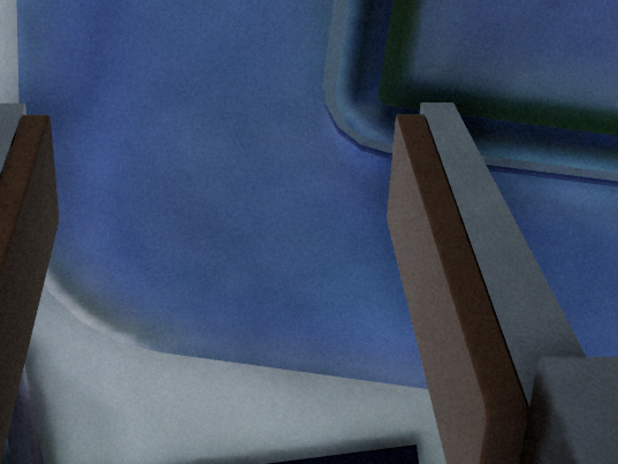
Question: My fingers vs point x=45, y=13: how far apart, left to right?
Options: left by 2.1 centimeters | right by 2.1 centimeters
Answer: left by 2.1 centimeters

Question: Tell me the distance from the viewpoint to point x=45, y=13.
Options: 20.4 centimeters | 12.3 centimeters | 33.9 centimeters
Answer: 12.3 centimeters

Question: For point x=45, y=13, give the up-or-down offset from the gripper's boresight in the wrist image. (Unit: cm)
Answer: up by 1.5 centimeters

